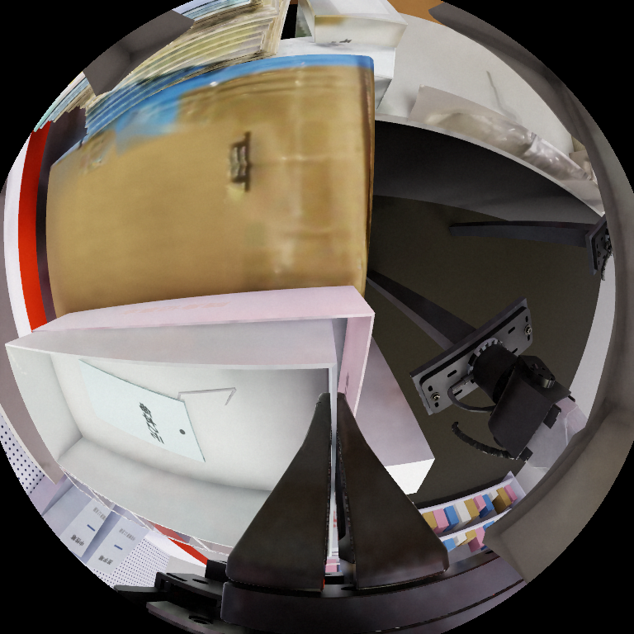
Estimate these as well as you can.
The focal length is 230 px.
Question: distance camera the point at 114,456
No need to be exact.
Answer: ~16 cm

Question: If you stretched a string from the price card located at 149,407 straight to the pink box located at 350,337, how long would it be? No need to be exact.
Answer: ~17 cm

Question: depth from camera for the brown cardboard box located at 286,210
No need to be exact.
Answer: ~16 cm

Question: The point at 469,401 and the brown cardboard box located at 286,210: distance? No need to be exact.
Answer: ~157 cm

